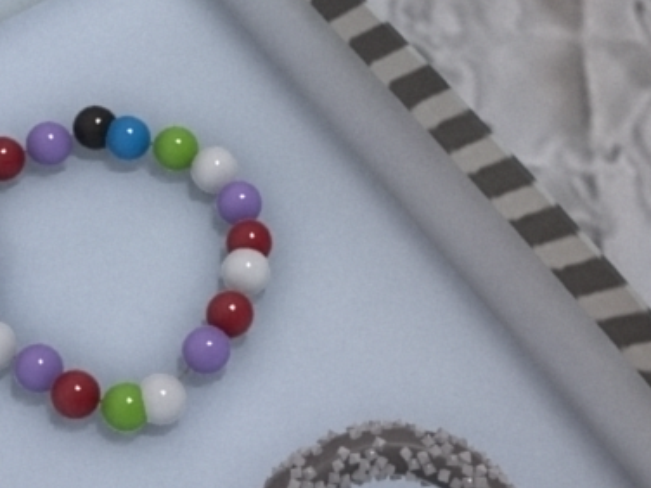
The multicolour round bead bracelet @ (125, 135) is at a depth of 305 mm.
By my estimate, the spot at (397, 483) is 281 mm from the camera.
In this image, the depth of the spot at (11, 137) is roughly 315 mm.
The actual distance between the multicolour round bead bracelet @ (125, 135) and the grey crystal-covered bangle @ (451, 464) is close to 110 mm.
The straight-line distance between the spot at (116, 374) and the spot at (11, 137) is 61 mm.
From the camera's viewpoint, the farther of the grey crystal-covered bangle @ (451, 464) and the spot at (175, 303) is the spot at (175, 303).
